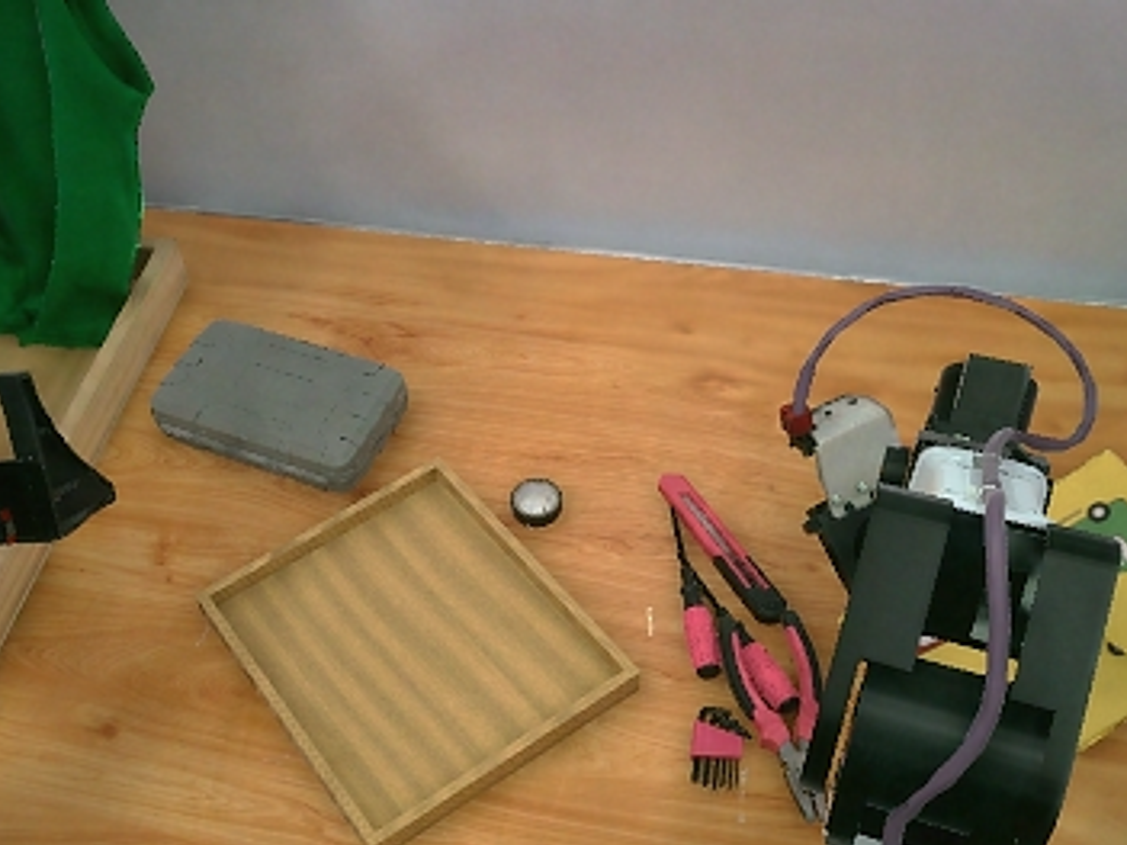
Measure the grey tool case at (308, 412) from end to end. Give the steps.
True size ≈ 20.3 cm
Opposite edges: (170, 370), (387, 437)
Apparent size = √((387 - 170)² + (437 - 370)²) = 227 px
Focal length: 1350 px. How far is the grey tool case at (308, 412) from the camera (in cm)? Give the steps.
Distance from the camera = focal length × true size / apparent size = 1350 × 20.3 / 227 = 120.7 cm
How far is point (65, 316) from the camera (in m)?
1.243
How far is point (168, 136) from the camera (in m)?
1.363
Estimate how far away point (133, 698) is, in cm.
102.3
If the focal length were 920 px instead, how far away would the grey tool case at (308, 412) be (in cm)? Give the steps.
Distance from the camera = focal length × true size / apparent size = 920 × 20.3 / 227 = 82.3 cm
